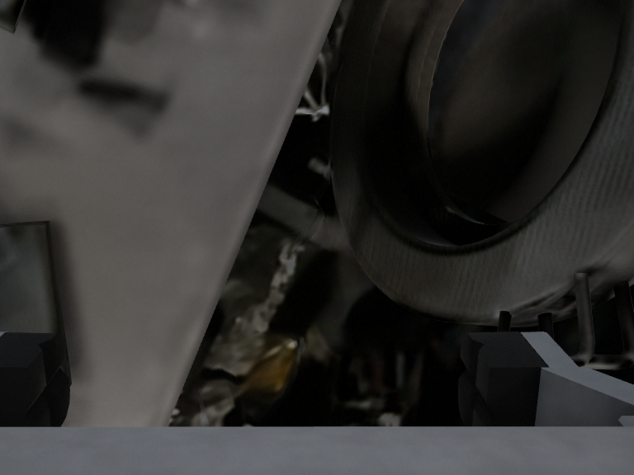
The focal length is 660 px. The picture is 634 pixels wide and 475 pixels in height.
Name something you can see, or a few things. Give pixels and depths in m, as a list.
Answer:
- large grey ring [546, 276]: 0.551 m

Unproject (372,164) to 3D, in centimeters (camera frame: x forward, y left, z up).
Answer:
(80.5, -6.7, 8.9)

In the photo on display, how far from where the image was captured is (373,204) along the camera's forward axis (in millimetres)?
777

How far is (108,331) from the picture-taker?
253 millimetres

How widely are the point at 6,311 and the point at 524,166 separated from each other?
0.596 m

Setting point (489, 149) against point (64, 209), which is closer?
point (64, 209)

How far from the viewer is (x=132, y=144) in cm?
23.5

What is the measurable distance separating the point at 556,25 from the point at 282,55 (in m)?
0.562

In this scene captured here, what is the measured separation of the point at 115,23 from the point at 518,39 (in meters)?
0.635

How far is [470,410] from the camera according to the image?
12.1 centimetres

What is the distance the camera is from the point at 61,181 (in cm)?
23.5

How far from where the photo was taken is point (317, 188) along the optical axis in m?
0.903

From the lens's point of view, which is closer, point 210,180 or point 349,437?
point 349,437

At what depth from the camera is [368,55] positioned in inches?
32.67

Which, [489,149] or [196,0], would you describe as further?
[489,149]

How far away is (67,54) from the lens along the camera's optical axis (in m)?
0.224

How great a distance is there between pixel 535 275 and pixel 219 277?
0.379m

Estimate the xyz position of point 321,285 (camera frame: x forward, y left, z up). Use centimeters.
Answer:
(98.3, -0.7, -7.2)
